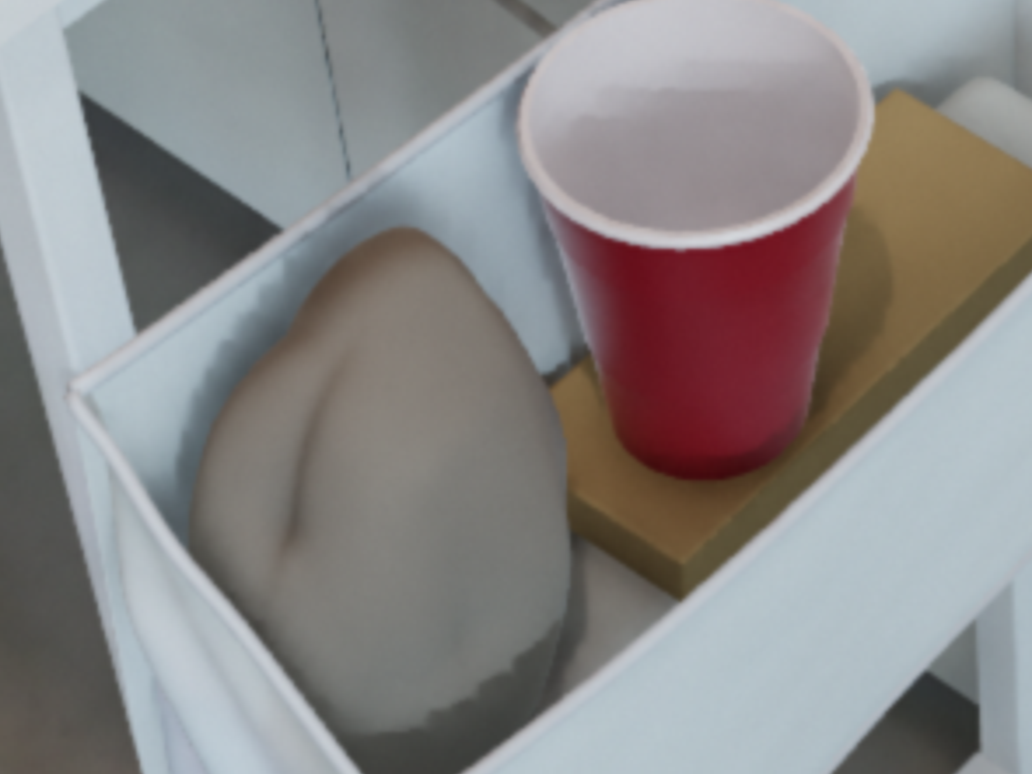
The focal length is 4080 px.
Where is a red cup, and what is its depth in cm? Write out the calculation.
Location: (701, 309)
Endpoints: (538, 195), (835, 263)
Size in pixels = sqrt((835 - 538)^2 + (263 - 195)^2) = 305 px
Physical size: about 8.5 cm
Depth = focal length * physical size / size in pixels = 4080 * 8.5 / 305 = 113.7 cm
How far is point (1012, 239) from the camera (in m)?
1.202
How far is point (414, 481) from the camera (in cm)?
102.0
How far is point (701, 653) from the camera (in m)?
1.105
